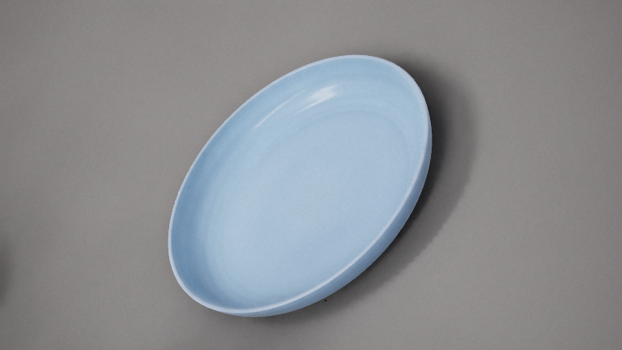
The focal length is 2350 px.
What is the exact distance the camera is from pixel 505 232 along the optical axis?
4.560ft

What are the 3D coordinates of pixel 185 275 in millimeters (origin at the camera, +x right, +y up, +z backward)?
(-81, -64, -1501)

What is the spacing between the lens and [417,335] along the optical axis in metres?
1.382

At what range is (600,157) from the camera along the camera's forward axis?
1.381m

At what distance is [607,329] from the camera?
1.299m

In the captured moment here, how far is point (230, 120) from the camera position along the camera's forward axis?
1559 millimetres

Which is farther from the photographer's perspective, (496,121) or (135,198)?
(135,198)

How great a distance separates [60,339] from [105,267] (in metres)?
0.058

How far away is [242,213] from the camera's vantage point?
1.533m

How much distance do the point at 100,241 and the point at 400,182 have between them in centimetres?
25.5

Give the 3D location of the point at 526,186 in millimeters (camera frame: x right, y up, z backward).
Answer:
(129, -7, -1402)

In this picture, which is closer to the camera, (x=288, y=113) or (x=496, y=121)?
(x=496, y=121)

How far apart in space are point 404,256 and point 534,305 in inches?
4.49

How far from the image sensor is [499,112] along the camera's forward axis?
4.774 ft

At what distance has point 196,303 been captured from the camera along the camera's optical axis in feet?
4.969

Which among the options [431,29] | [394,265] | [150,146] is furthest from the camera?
[150,146]

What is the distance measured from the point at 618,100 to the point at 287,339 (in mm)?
249
